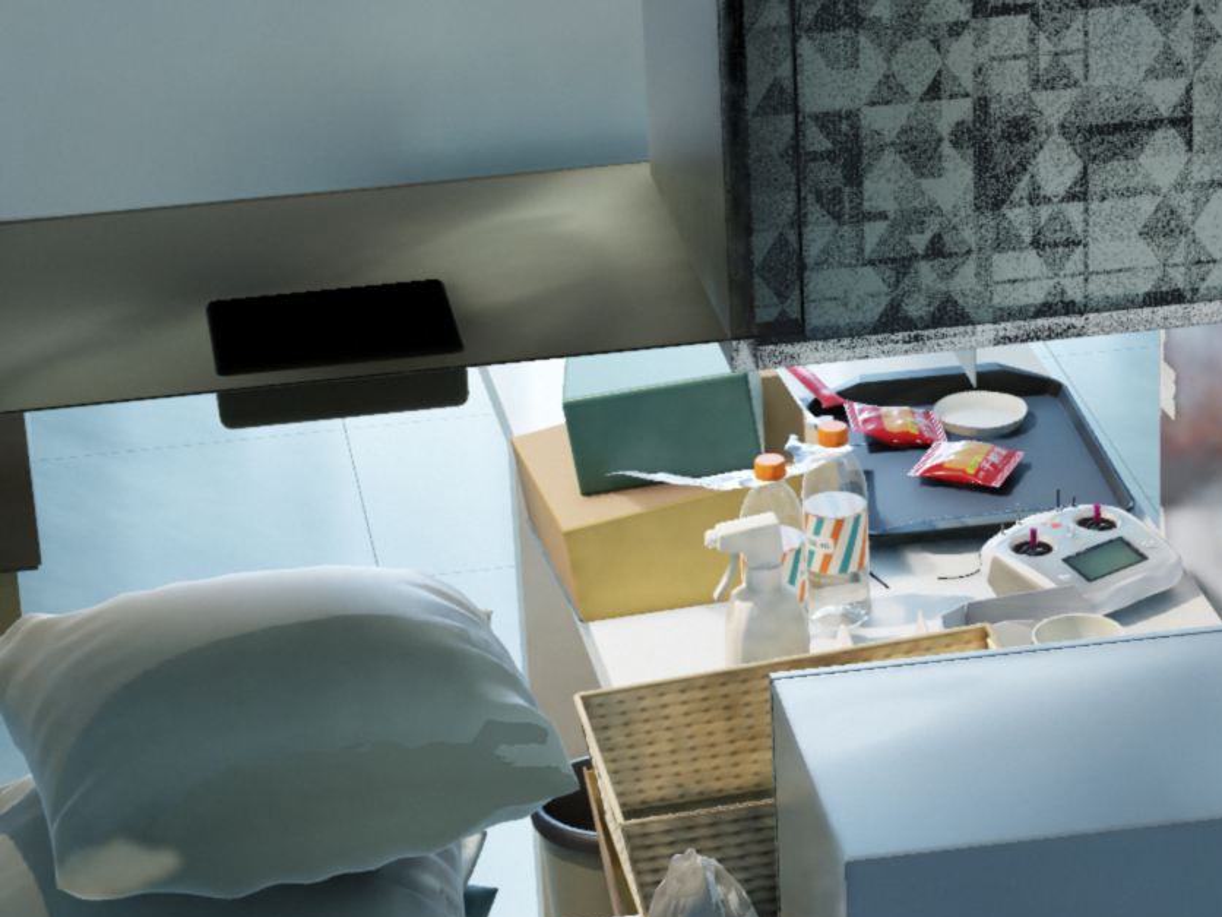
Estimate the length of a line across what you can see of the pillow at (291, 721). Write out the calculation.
Real size ≈ 35.6 cm
Edges: (33, 778), (521, 672)
Apparent size = √((521 − 33)² + (778 − 672)²) = 499 px
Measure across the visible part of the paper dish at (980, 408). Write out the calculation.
Real size ≈ 10.1 cm
Edges: (934, 413), (1025, 413)
Apparent size = 1025 − 934 = 91 px
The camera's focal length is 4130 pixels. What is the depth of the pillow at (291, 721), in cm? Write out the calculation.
Depth = focal length × real size ÷ apparent size = 4130 × 35.6 ÷ 499 = 294.6 cm
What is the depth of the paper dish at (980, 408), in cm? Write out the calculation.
Depth = focal length × real size ÷ apparent size = 4130 × 10.1 ÷ 91 = 458.4 cm
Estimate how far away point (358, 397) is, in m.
2.784
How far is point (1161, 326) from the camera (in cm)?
283.7
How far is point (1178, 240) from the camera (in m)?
2.812
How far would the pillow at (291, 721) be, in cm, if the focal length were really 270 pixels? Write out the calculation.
Depth = focal length × real size ÷ apparent size = 270 × 35.6 ÷ 499 = 19.3 cm
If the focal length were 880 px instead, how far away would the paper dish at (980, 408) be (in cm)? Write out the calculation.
Depth = focal length × real size ÷ apparent size = 880 × 10.1 ÷ 91 = 97.7 cm
